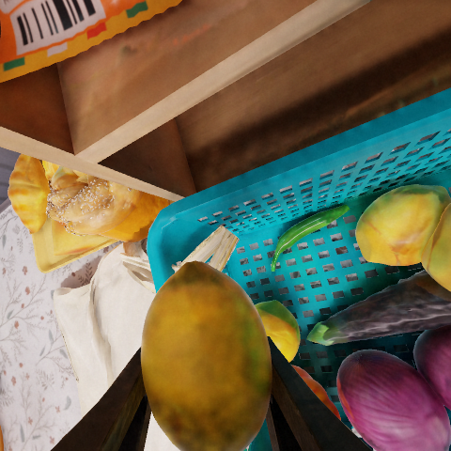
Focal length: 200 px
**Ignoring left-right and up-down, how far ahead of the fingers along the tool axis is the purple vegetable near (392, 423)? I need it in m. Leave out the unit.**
0.009

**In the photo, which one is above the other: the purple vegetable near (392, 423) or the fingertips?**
the fingertips

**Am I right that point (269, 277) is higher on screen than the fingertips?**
yes

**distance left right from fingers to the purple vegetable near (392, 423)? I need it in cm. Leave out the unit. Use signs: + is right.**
12.8

